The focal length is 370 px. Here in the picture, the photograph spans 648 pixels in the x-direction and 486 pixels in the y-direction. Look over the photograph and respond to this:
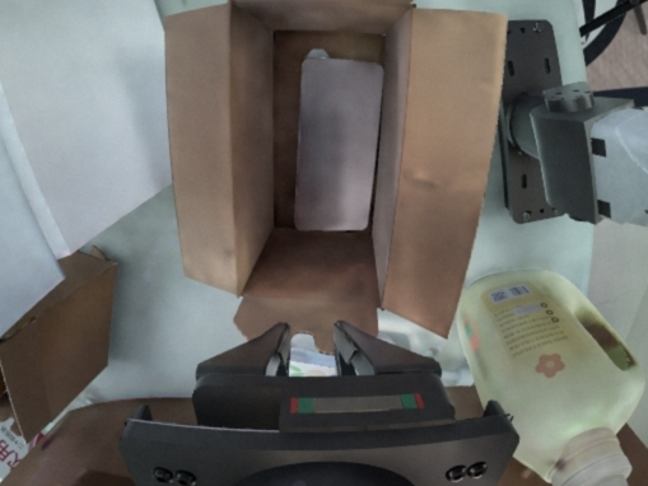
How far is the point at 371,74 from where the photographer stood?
310 millimetres

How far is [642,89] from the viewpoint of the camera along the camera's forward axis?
2.282 feet

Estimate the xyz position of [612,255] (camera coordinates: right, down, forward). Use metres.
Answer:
(0.891, 0.023, 0.902)

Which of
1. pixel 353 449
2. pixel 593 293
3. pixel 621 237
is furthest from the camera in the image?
pixel 593 293

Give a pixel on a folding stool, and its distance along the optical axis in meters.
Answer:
(583, 32), 0.605 meters

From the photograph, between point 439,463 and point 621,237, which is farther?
point 621,237

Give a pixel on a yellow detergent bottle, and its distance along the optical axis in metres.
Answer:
[563, 367], 0.241 metres

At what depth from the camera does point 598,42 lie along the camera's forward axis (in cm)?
66.8

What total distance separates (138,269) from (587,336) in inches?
19.70

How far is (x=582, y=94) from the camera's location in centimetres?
18.7

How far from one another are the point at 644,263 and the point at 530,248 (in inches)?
38.18

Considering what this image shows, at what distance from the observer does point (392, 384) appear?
0.093 meters

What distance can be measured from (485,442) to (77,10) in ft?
1.089

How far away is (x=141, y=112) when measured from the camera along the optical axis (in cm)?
26.2

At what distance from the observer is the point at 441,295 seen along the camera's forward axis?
22.7 cm

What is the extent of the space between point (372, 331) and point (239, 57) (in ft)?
0.657

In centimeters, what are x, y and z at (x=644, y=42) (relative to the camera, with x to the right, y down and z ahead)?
(87.8, -55.7, 63.9)

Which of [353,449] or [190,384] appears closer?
[353,449]

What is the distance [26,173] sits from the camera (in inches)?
6.03
